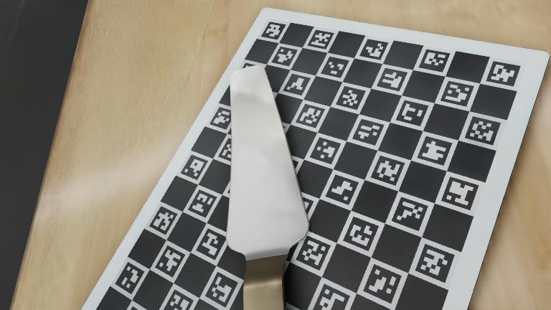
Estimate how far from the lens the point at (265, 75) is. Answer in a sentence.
The camera is 27.2 cm from the point at (265, 75).
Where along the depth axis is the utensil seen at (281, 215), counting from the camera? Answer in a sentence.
The camera is 24.5 cm from the utensil seen at (281, 215).
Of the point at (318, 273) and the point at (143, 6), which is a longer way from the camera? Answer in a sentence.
That would be the point at (143, 6).
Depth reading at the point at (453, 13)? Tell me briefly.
Around 28.3 cm.
